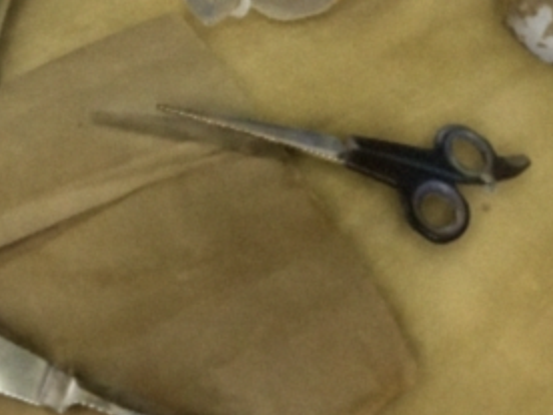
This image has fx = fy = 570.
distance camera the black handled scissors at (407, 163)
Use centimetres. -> 24.4
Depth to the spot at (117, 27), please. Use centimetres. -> 27.0
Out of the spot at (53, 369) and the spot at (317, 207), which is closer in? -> spot at (53, 369)
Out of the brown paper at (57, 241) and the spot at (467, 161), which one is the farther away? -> spot at (467, 161)
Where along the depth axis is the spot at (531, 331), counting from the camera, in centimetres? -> 22.5
